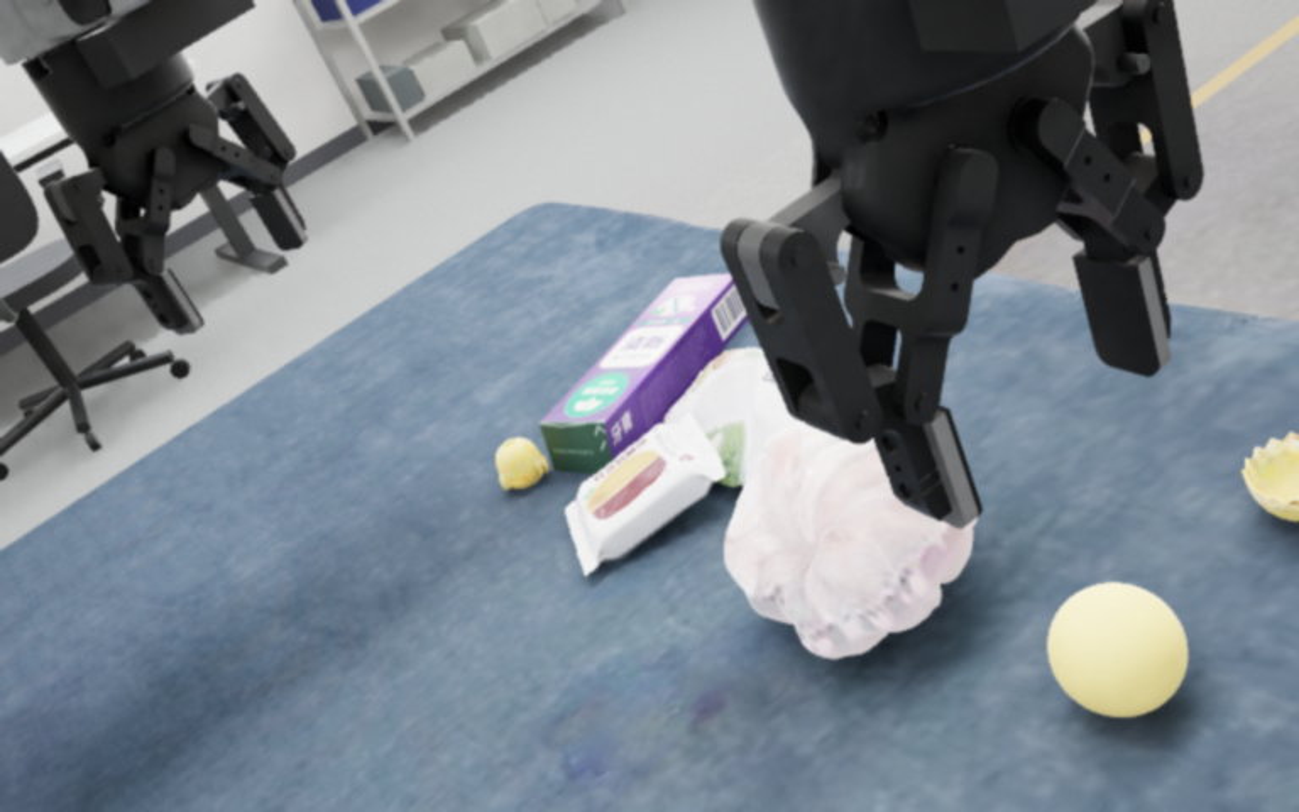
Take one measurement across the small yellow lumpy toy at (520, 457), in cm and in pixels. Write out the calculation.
True span ≈ 3.3 cm
Endpoints: (516, 438), (527, 487)
Span in the image = √((527 - 516)² + (487 - 438)²) = 50 px
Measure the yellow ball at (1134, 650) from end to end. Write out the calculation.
True span ≈ 4.9 cm
Endpoints: (1048, 650), (1186, 650)
Span in the image = 1186 - 1048 = 138 px
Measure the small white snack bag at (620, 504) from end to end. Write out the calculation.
True span ≈ 9.9 cm
Endpoints: (573, 540), (708, 440)
Span in the image = √((708 - 573)² + (540 - 440)²) = 168 px
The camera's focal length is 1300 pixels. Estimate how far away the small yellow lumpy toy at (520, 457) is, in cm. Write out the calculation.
Distance from the camera = focal length · true span / span in the image = 1300 · 3.3 / 50 = 85.8 cm
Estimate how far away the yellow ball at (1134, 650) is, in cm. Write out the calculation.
Distance from the camera = focal length · true span / span in the image = 1300 · 4.9 / 138 = 46.2 cm
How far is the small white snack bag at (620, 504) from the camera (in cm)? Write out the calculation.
Distance from the camera = focal length · true span / span in the image = 1300 · 9.9 / 168 = 76.6 cm
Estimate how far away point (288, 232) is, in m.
0.780
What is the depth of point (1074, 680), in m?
0.486
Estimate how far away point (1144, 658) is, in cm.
47.3
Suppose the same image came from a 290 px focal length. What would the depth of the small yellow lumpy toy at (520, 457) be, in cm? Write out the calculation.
Distance from the camera = focal length · true span / span in the image = 290 · 3.3 / 50 = 19.1 cm
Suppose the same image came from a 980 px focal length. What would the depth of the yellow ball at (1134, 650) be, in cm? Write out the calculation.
Distance from the camera = focal length · true span / span in the image = 980 · 4.9 / 138 = 34.8 cm
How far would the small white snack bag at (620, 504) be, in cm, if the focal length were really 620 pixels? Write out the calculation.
Distance from the camera = focal length · true span / span in the image = 620 · 9.9 / 168 = 36.5 cm
